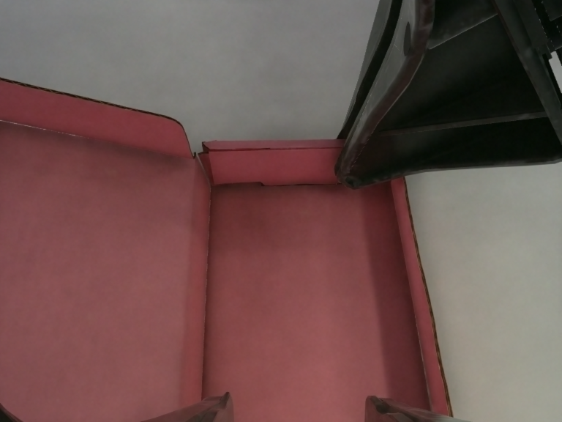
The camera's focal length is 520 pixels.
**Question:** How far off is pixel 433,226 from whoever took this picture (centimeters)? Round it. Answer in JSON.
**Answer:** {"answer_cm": 21}

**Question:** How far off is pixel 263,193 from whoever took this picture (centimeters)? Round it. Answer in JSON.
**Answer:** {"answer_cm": 22}

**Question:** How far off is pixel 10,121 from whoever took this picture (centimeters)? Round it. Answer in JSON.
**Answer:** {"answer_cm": 17}

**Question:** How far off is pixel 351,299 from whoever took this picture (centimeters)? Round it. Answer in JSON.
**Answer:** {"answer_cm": 19}

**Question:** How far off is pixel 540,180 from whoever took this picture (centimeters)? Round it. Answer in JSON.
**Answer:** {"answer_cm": 22}

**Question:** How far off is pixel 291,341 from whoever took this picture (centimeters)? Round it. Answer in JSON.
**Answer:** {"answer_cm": 18}

